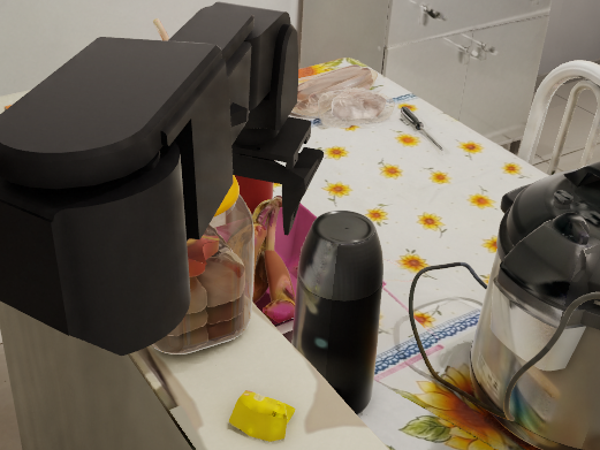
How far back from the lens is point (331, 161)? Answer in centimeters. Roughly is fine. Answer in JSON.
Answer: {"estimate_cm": 167}
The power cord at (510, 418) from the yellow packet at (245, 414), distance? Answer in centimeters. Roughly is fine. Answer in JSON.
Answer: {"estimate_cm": 33}
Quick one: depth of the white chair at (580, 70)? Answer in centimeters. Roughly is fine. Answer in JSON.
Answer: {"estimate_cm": 160}
